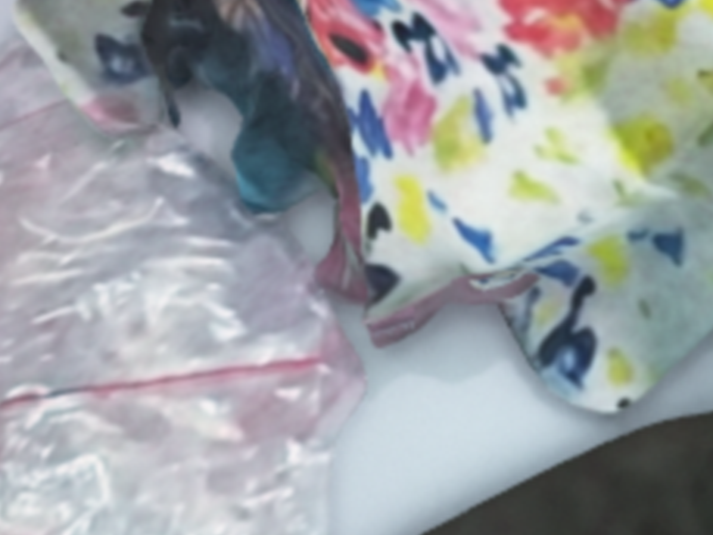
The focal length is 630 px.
> Point (505, 502) — depth? Use a full sentence.
Point (505, 502) is at a depth of 22.4 cm.
> distance camera point (505, 17)
Use a full sentence.
The camera's distance to point (505, 17) comes out to 23.3 cm.
> Distance of point (611, 20) relative to point (505, 502)? Use a full sentence.
The Euclidean distance from point (505, 502) to point (611, 20) measures 19.3 cm.
> What's the camera's distance to point (453, 17)? Use a full sentence.
From the viewpoint of this photo, point (453, 17) is 22.6 cm away.
> Point (453, 499) from point (505, 17), distance? Use a full sentence.
Point (453, 499) and point (505, 17) are 18.7 cm apart.
